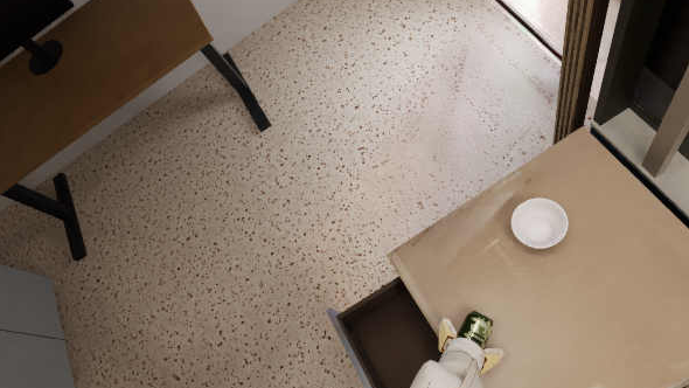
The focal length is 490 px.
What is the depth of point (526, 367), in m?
1.103
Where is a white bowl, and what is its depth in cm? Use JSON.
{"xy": [540, 224], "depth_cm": 120.3}
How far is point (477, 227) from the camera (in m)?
1.256
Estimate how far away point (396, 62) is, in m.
2.598
